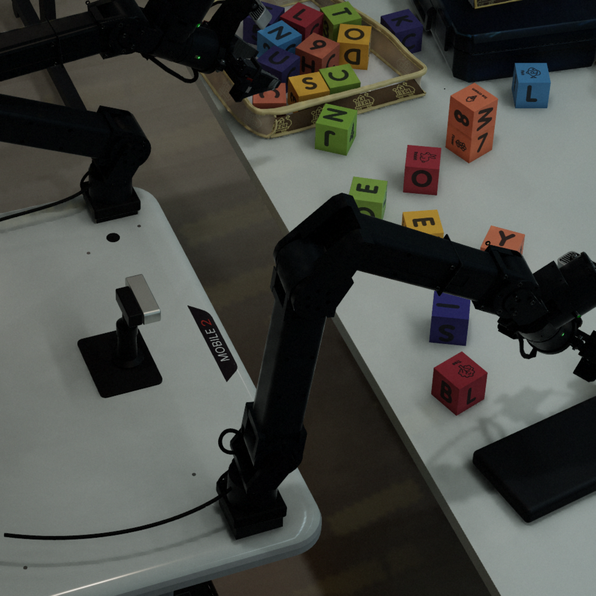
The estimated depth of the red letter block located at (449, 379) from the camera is 2.58 metres.
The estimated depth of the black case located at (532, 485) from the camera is 2.49 metres.
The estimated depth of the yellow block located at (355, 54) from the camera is 3.11 metres.
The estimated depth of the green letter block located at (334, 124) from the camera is 2.95 metres.
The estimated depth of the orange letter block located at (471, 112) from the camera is 2.91 metres.
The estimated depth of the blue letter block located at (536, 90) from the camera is 3.05 metres.
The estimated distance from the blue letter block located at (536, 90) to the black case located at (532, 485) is 0.79 metres.
